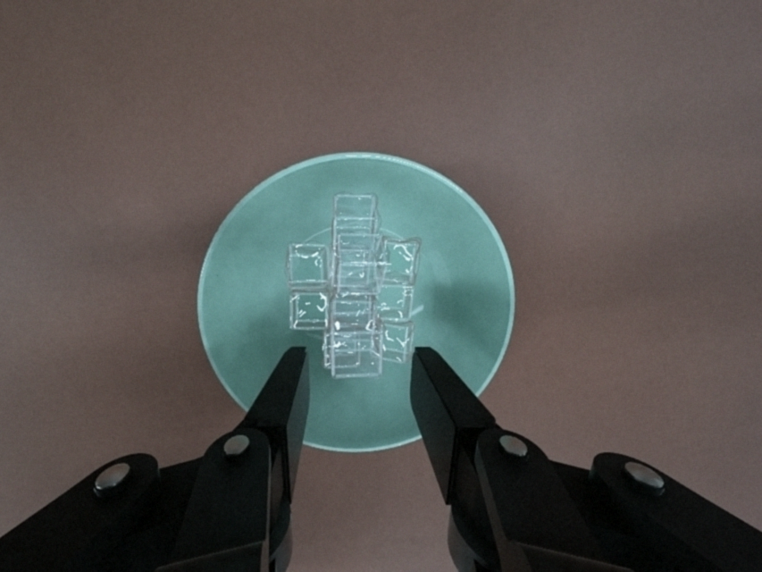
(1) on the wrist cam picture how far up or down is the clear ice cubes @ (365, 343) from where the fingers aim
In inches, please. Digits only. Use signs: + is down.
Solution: -0.3
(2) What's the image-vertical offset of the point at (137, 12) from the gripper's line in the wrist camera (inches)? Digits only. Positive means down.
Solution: -6.1
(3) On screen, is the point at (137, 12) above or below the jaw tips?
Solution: above
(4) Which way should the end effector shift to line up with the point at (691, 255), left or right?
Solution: right
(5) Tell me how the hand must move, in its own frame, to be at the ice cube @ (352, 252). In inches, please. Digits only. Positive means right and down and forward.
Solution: -0.1, -1.6, 1.0
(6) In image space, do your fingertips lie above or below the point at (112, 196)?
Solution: below
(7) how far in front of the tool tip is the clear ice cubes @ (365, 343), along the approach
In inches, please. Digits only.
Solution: 0.3
